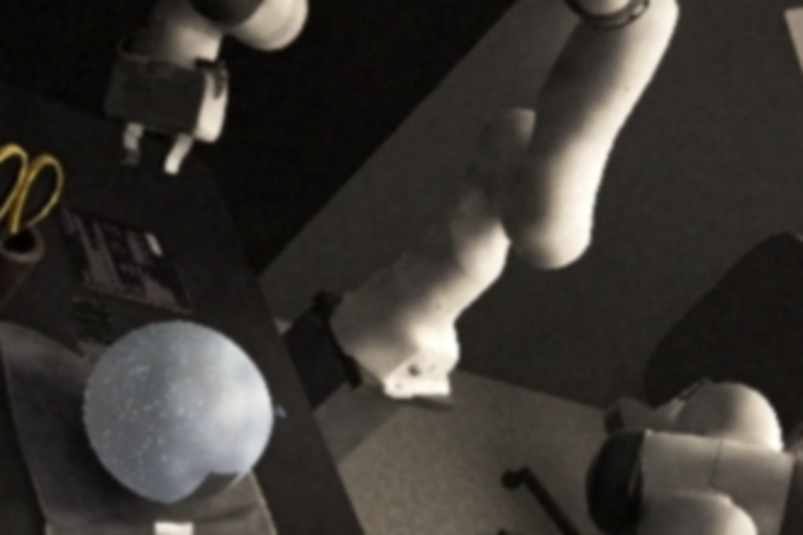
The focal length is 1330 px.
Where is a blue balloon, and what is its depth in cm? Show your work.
Location: (184, 423)
Endpoints: (112, 476), (239, 349)
Size in pixels = √((239 - 112)² + (476 - 349)²) = 180 px
Real size ≈ 17.8 cm
Depth = focal length · real size / size in pixels = 1330 · 17.8 / 180 = 131.5 cm
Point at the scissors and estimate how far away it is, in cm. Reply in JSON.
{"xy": [20, 177], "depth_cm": 131.4}
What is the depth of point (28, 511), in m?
1.272
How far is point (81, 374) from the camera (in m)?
1.438
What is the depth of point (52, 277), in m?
1.521
